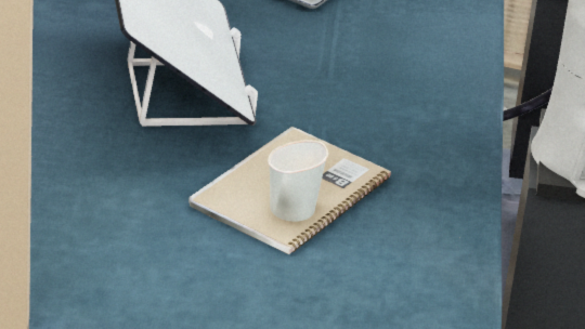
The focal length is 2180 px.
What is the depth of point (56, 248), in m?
2.522
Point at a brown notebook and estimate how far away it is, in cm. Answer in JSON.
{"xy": [232, 202], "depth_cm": 260.2}
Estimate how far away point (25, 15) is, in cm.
210.4
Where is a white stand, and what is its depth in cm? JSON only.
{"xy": [148, 122], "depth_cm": 274.2}
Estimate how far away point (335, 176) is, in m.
2.661
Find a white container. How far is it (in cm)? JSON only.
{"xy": [298, 202], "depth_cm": 256.3}
